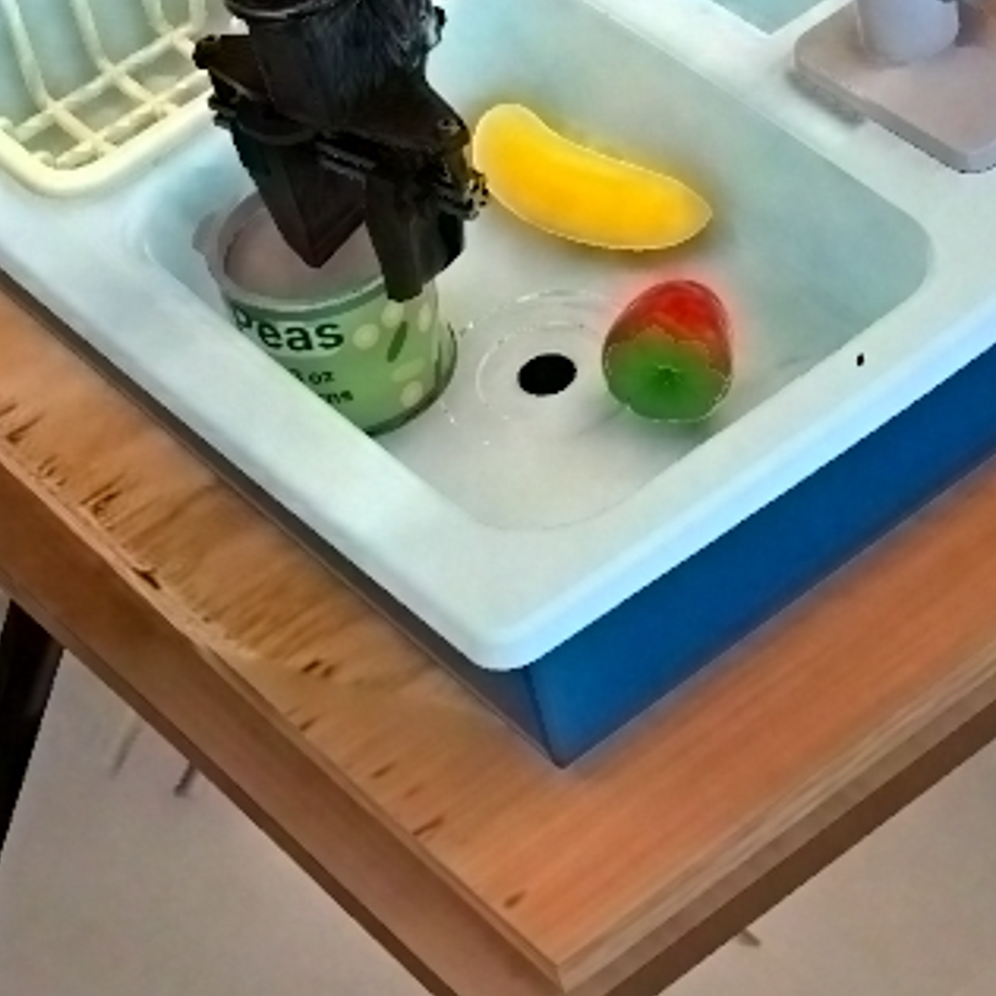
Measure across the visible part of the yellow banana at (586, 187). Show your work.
Actual span ~ 2.8 cm
Edge pixels: (563, 236), (602, 154)
Apparent span = sqrt((602 - 563)**2 + (236 - 154)**2) = 91 px
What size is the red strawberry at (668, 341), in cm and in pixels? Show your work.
Actual span ~ 4.1 cm
Edge pixels: (668, 281), (668, 421)
Apparent span = 421 - 281 = 140 px
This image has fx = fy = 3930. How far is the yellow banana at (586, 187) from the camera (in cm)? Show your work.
Distance = focal length * actual span / apparent span = 3930 * 2.8 / 91 = 120.9 cm
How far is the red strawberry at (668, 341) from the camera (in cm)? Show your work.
Distance = focal length * actual span / apparent span = 3930 * 4.1 / 140 = 115.1 cm
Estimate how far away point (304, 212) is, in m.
1.137
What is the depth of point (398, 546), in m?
1.060
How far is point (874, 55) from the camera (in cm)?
115.2
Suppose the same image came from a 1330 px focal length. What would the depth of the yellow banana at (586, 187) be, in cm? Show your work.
Distance = focal length * actual span / apparent span = 1330 * 2.8 / 91 = 40.9 cm
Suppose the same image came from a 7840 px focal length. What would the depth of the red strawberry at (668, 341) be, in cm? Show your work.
Distance = focal length * actual span / apparent span = 7840 * 4.1 / 140 = 229.6 cm
